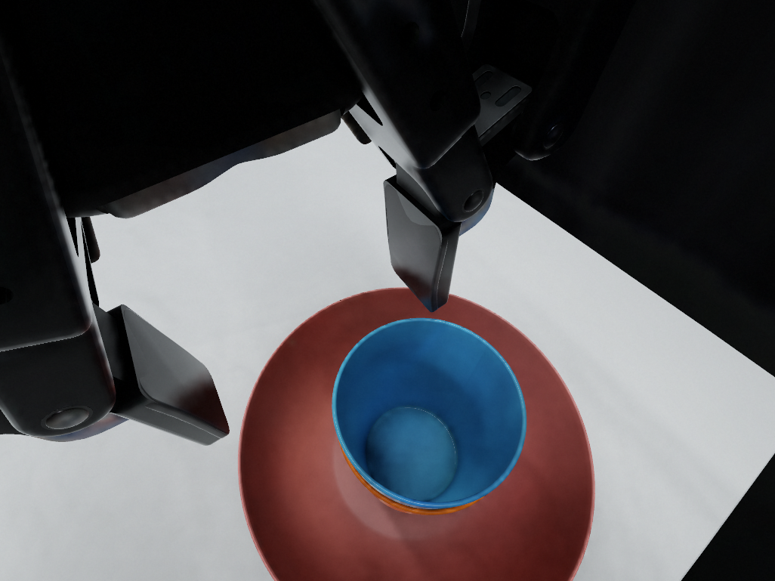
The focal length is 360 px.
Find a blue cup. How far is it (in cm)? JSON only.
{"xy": [448, 431], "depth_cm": 21.6}
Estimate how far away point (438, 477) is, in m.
0.200
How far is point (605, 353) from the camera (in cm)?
27.8
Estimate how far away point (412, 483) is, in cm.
19.8
